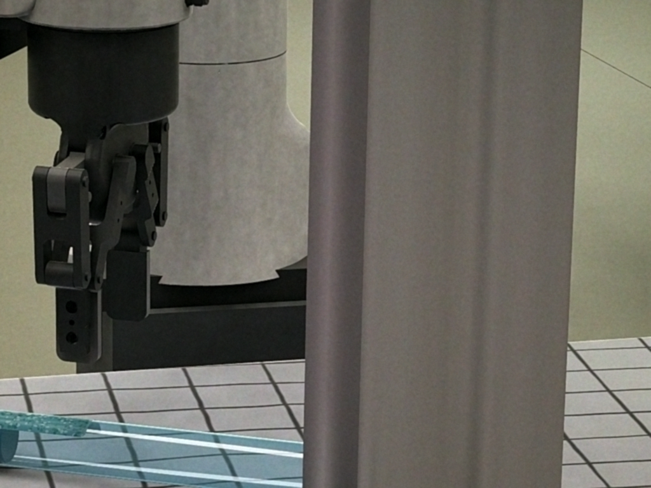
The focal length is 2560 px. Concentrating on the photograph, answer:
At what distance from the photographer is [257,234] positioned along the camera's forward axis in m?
1.631

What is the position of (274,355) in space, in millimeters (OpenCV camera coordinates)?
(-32, 72, 1645)

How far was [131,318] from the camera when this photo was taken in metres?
1.339

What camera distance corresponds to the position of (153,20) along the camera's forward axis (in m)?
1.230

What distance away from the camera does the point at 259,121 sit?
1.623m

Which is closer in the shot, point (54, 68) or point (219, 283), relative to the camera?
point (54, 68)

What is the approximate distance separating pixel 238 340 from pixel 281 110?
150mm

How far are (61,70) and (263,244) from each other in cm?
41.5

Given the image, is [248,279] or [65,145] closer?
[65,145]

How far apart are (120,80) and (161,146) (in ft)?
0.337

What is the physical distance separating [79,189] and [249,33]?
40.6cm

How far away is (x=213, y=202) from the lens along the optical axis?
1617 millimetres

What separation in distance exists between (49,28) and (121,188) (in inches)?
3.41

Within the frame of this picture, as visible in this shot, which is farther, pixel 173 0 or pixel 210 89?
pixel 210 89

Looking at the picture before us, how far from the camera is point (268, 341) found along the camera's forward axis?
164.2 centimetres

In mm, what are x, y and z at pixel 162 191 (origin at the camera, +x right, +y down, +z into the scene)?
(-85, -27, 1343)

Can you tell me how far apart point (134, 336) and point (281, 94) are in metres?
0.181

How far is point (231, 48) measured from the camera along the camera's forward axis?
5.247 ft

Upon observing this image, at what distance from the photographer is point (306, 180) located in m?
1.670

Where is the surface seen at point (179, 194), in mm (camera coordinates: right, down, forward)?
(-92, -31, 1616)

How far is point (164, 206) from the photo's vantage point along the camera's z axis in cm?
134.9
